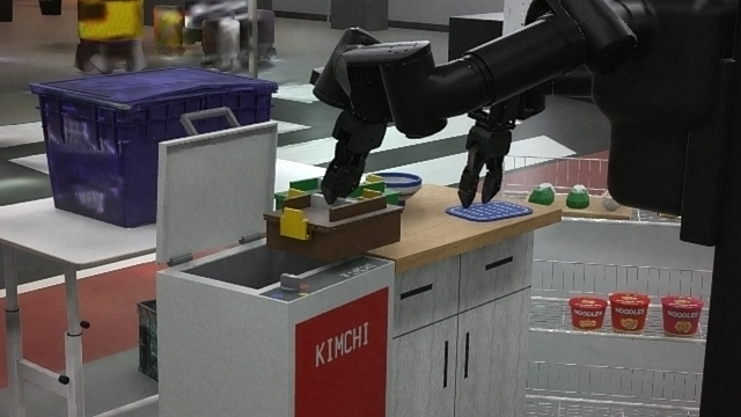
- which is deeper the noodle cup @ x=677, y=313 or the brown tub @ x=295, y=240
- Of the noodle cup @ x=677, y=313 and the brown tub @ x=295, y=240, the more distant from the viewpoint is the noodle cup.
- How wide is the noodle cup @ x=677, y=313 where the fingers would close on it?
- The width of the noodle cup @ x=677, y=313 is 0.08 meters.
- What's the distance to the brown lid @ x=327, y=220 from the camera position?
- The depth of the brown lid @ x=327, y=220 is 2.08 meters.
